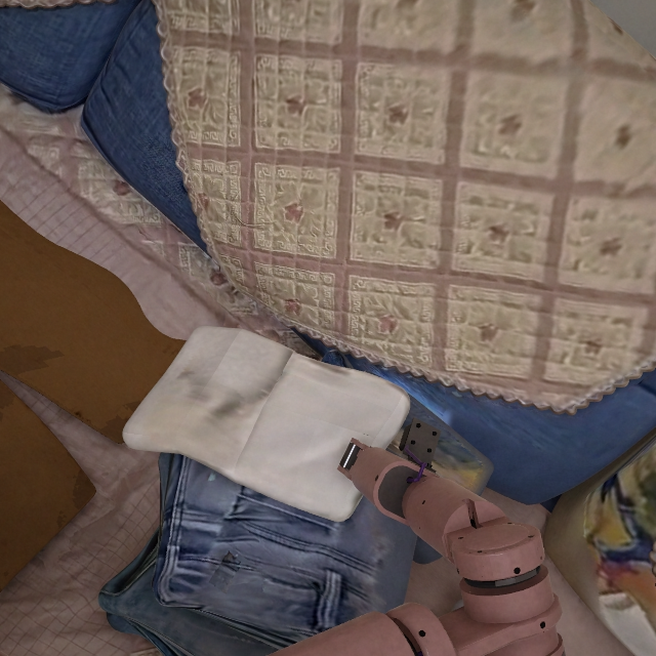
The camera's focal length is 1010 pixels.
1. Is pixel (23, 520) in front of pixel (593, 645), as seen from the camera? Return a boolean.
True
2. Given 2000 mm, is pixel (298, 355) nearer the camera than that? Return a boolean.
True
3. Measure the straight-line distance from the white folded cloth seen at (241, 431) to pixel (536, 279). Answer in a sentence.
As the crow flies, the white folded cloth seen at (241, 431) to pixel (536, 279) is 399 mm.
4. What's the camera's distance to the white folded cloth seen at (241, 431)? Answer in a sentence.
Looking through the camera, the white folded cloth seen at (241, 431) is about 994 mm away.
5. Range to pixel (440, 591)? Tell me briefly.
Pixel (440, 591) has a depth from the camera of 1289 mm.
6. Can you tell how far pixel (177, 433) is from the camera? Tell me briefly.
Pixel (177, 433) is at a depth of 977 mm.
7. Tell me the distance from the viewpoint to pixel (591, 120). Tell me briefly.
Pixel (591, 120) appears at a camera distance of 1077 mm.
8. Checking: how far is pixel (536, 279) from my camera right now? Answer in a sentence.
From the viewpoint of this photo, pixel (536, 279) is 1162 mm away.
